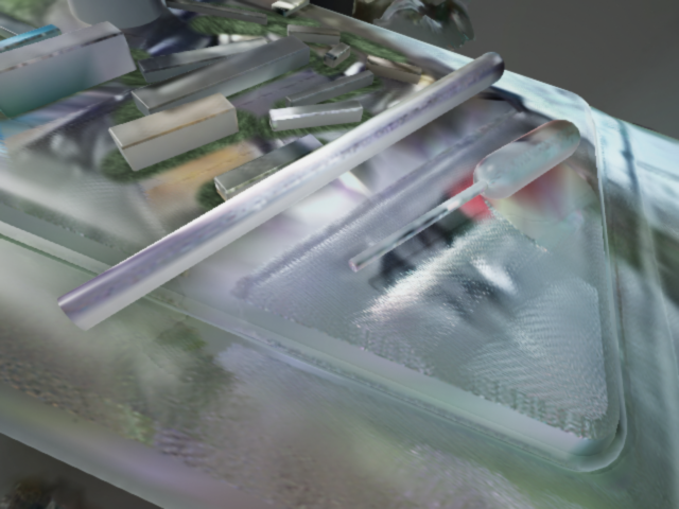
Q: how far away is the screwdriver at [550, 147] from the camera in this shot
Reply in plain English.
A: The estimated depth of the screwdriver at [550, 147] from the camera is 18.0 cm.
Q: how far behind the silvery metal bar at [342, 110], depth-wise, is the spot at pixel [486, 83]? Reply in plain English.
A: The front-to-back separation from the silvery metal bar at [342, 110] back to the spot at pixel [486, 83] is 3.0 cm.
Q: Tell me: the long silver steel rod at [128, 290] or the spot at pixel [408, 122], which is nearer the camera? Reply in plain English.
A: Depth-wise, of the long silver steel rod at [128, 290] and the spot at pixel [408, 122], the nearer is the long silver steel rod at [128, 290].
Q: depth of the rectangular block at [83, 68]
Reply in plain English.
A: Looking through the camera, the rectangular block at [83, 68] is about 18.0 cm away.
